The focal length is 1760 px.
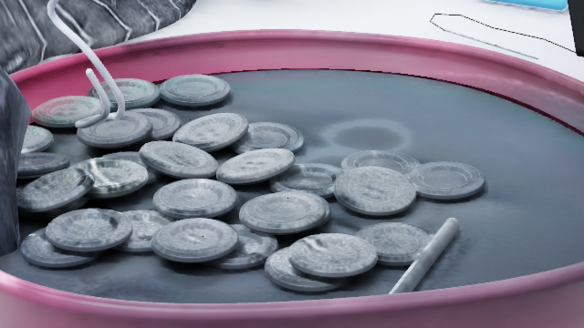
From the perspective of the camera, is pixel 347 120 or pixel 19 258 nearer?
pixel 19 258

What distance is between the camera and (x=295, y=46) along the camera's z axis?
2.079 ft

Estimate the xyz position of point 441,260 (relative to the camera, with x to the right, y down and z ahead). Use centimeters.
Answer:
(4.2, 2.7, 49.5)

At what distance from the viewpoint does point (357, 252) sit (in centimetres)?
48.5

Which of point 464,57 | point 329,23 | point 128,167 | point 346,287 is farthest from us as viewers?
point 329,23

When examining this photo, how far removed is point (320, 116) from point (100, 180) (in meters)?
0.095

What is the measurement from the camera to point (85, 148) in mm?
568

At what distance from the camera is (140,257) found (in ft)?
1.629

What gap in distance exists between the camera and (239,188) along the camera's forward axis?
53.8 cm

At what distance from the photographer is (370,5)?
0.704 m

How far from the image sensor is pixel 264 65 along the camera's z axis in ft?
2.070

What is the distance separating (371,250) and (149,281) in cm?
6.2

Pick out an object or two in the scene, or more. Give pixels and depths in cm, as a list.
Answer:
- grey button (389,188): 52.8 cm

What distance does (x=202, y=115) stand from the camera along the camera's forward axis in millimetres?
594

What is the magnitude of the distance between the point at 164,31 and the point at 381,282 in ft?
0.736

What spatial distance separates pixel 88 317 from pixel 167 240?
3.24 inches

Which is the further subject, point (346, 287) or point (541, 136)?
point (541, 136)

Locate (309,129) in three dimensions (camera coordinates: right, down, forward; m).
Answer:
(0.006, -0.011, 0.582)
